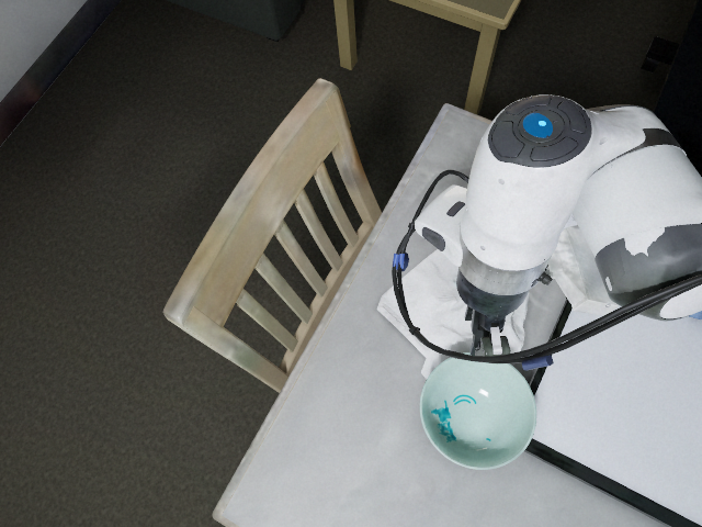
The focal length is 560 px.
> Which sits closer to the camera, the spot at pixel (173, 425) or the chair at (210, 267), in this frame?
The chair at (210, 267)
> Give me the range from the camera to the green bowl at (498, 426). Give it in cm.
78 cm
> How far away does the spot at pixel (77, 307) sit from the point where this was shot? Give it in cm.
171 cm
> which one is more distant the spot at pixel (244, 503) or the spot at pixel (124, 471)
The spot at pixel (124, 471)
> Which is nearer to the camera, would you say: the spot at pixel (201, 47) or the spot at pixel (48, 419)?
The spot at pixel (48, 419)
